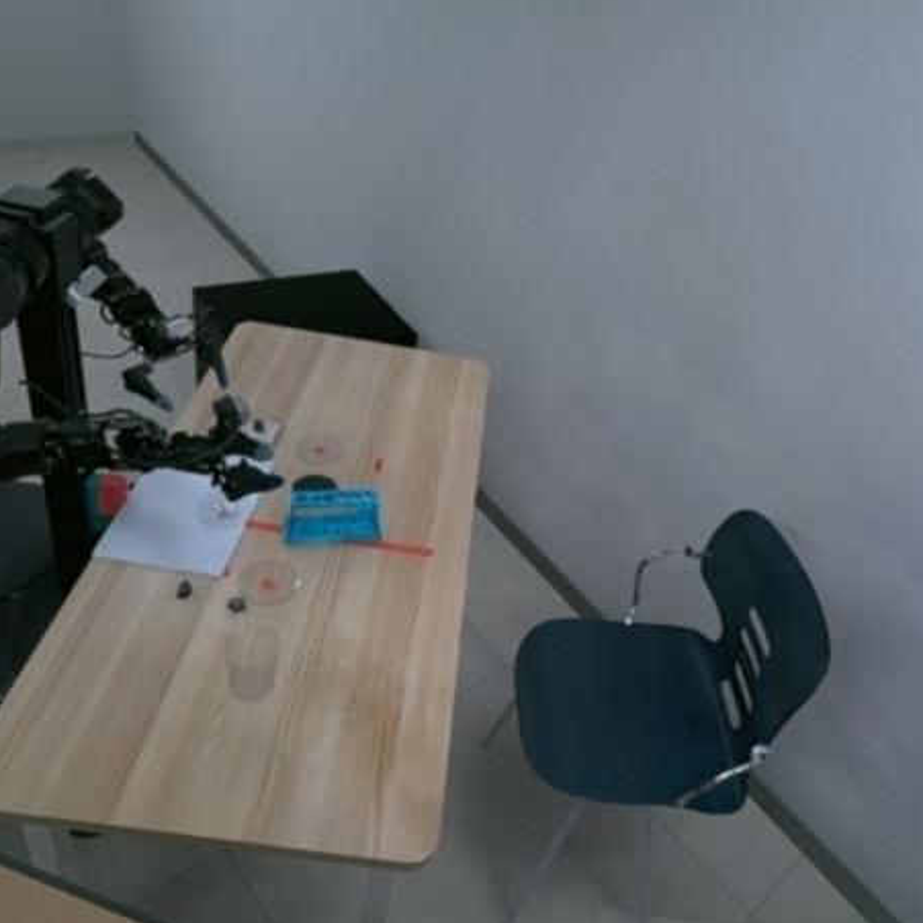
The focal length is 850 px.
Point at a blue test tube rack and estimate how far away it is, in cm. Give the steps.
Location: (344, 529)
Edge pixels: (284, 519), (376, 513)
Apparent size = sqrt((376 - 284)^2 + (519 - 513)^2) = 92 px
True size: about 15.7 cm
Distance = focal length * true size / apparent size = 850 * 15.7 / 92 = 145.1 cm
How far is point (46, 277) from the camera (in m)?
1.184
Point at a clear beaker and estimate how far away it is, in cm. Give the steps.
Location: (254, 678)
Edge pixels: (252, 622), (252, 703)
Apparent size = 703 - 622 = 81 px
True size: about 11.3 cm
Distance = focal length * true size / apparent size = 850 * 11.3 / 81 = 118.6 cm
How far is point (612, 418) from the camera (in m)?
2.151
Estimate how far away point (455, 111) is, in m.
2.356
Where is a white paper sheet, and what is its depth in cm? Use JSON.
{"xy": [166, 506], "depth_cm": 148.2}
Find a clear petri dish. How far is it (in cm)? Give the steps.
Location: (260, 576)
Edge pixels: (237, 583), (300, 583)
Apparent size = 300 - 237 = 63 px
True size: about 9.9 cm
Distance = focal length * true size / apparent size = 850 * 9.9 / 63 = 133.6 cm
